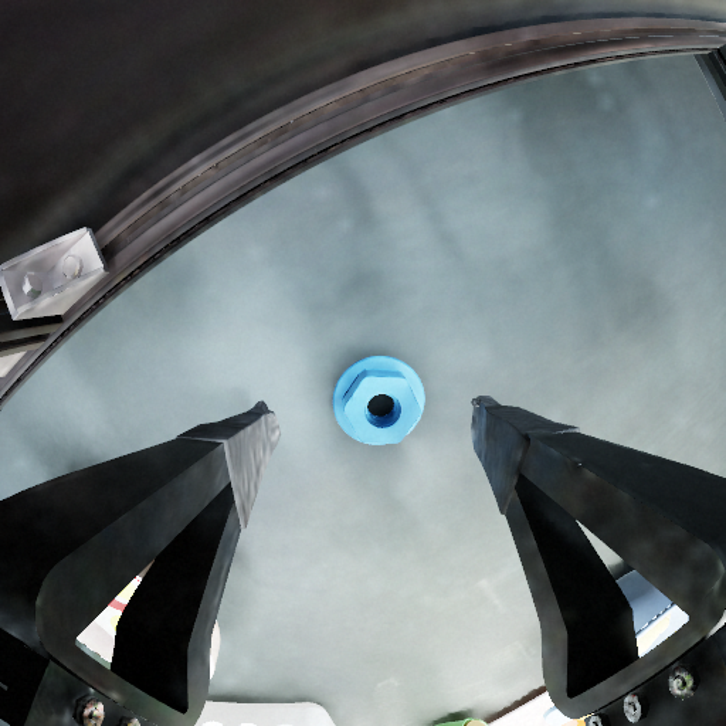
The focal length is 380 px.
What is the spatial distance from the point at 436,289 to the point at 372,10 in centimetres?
10.0

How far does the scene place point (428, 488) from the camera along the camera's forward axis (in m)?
0.150

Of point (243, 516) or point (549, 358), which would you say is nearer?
point (243, 516)

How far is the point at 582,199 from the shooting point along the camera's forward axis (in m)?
0.133

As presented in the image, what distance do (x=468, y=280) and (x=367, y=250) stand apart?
0.130 ft

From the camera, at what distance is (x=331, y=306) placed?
0.440ft

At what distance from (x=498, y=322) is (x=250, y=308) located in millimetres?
95

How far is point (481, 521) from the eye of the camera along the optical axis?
0.156m

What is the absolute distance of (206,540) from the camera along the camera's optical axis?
6.5cm

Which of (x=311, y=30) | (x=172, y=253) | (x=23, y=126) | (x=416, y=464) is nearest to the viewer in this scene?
(x=23, y=126)

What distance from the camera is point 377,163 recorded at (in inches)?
4.95

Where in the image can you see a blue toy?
(392, 373)

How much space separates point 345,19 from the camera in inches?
2.99

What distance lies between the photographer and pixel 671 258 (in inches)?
5.53

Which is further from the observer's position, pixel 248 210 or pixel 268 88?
pixel 248 210

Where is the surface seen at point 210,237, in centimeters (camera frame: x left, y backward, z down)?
(5.7, -12.6, -4.7)

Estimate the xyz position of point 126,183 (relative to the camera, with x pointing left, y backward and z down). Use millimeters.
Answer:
(86, -107, -65)

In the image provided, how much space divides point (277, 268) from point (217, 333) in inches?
1.30
